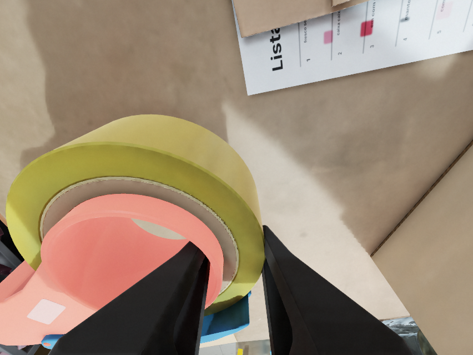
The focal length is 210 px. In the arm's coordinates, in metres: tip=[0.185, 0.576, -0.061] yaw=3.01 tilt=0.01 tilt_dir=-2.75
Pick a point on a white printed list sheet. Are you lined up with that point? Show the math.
White printed list sheet: at (292, 59)
Where the gripper would land: (235, 207)
Offset right in the image ≈ 0.041 m
Offset up in the image ≈ 0.084 m
Image right, in the arm's axes = (cos(yaw), sin(yaw)) = (cos(3.01), sin(3.01)) = (-0.991, 0.131)
Image up, in the arm's axes = (-sin(yaw), cos(yaw)) = (-0.131, -0.991)
Move = offset right * image right + offset up * image up = 0.041 * (-0.991, 0.131) + 0.084 * (-0.131, -0.991) = (-0.052, -0.078) m
Target = tip + move = (0.185, 0.576) + (-0.052, -0.078) = (0.133, 0.498) m
Distance to move = sqrt((-0.052)^2 + (-0.078)^2) = 0.094 m
Lined up (within 0.02 m)? 0.094 >= 0.02, so no
